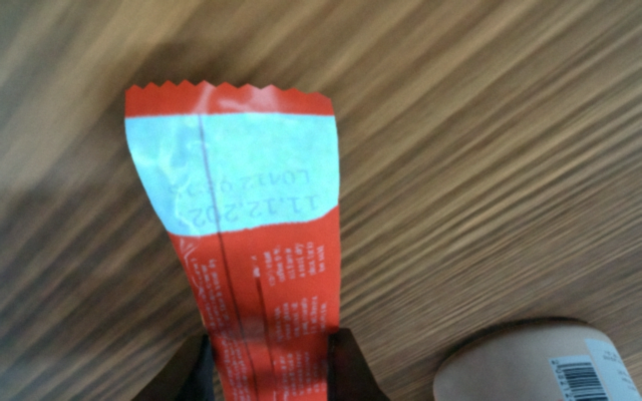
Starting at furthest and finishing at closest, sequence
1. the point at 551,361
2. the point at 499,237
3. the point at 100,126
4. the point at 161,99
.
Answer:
the point at 551,361
the point at 499,237
the point at 100,126
the point at 161,99

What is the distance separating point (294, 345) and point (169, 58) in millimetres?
66

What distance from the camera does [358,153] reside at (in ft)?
0.406

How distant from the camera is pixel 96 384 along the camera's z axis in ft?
0.625

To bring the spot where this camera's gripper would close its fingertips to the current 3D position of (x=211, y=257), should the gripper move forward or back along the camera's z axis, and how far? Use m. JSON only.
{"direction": "back", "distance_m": 0.036}

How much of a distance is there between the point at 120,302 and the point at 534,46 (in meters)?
0.116

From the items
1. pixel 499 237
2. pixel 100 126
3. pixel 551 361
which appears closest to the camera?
pixel 100 126

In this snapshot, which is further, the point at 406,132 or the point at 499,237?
the point at 499,237

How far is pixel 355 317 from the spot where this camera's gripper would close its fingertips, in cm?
4.5

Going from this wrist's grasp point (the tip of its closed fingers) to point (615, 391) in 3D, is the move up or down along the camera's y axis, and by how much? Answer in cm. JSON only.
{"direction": "down", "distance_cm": 2.2}

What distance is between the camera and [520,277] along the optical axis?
0.572ft

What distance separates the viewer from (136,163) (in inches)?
3.67

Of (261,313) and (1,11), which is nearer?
(1,11)

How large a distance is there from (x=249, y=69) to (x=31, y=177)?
0.162 ft

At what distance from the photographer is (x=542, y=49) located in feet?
0.358

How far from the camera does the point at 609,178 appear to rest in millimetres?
143

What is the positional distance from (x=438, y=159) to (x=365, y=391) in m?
0.053

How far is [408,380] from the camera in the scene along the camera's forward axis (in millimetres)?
224

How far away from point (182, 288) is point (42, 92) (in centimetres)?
6.8

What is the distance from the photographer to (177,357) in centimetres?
12.1

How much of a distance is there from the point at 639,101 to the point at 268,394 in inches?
4.18

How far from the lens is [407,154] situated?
4.97 inches

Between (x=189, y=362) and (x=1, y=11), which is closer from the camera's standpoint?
(x=1, y=11)

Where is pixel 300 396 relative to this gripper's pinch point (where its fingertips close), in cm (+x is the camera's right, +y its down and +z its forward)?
(0.6, 1.2, 0.6)

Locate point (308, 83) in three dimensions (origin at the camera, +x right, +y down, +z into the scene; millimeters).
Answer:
(-2, -21, 108)

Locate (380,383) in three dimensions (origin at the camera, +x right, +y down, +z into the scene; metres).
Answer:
(0.022, 0.068, 0.223)

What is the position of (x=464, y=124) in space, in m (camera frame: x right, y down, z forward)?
(0.029, -0.015, 0.121)
